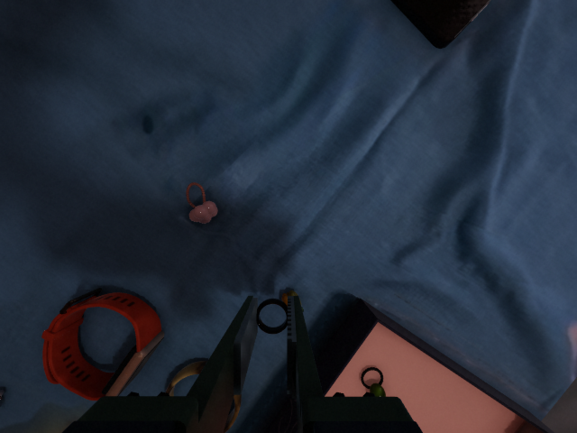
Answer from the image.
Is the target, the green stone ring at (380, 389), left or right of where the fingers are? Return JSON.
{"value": "right"}
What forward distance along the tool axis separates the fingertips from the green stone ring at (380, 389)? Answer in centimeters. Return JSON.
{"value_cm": 3.2}
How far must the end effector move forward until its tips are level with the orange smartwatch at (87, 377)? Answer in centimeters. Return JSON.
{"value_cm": 2.4}
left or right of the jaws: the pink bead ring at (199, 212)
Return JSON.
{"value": "left"}
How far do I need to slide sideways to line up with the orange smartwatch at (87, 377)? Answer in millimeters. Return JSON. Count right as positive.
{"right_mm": -147}
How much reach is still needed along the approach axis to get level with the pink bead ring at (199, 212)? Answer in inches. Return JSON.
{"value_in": 0.5}
